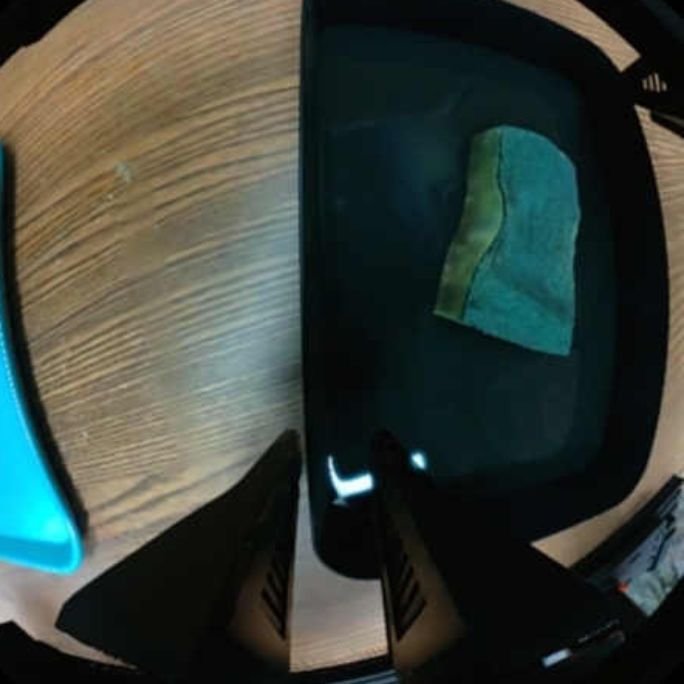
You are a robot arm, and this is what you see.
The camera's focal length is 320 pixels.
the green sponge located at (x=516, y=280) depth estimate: 4.4 inches
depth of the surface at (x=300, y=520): 5.7 inches
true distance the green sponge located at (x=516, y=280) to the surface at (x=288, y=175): 4.1 inches
